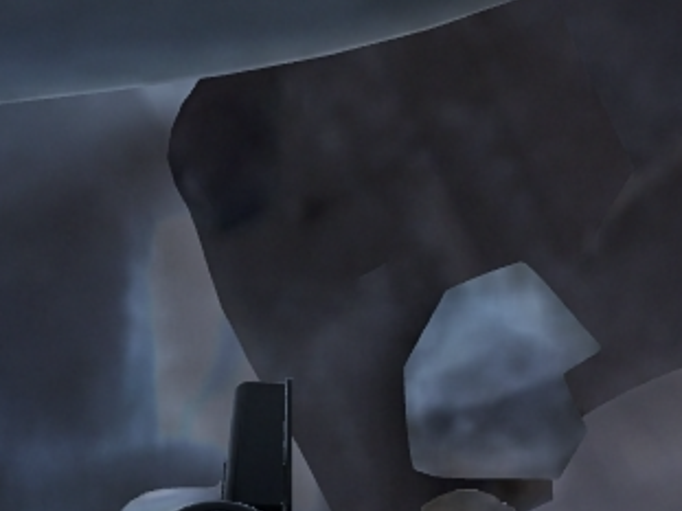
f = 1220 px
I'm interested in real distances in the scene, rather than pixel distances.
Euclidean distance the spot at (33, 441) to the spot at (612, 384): 8.0 inches
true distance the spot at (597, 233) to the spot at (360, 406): 3.8 inches
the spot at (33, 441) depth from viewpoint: 7.4 inches
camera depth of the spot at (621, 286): 13.4 inches
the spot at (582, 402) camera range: 13.6 inches
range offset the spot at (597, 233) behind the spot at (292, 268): 2.2 inches
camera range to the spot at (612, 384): 13.6 inches
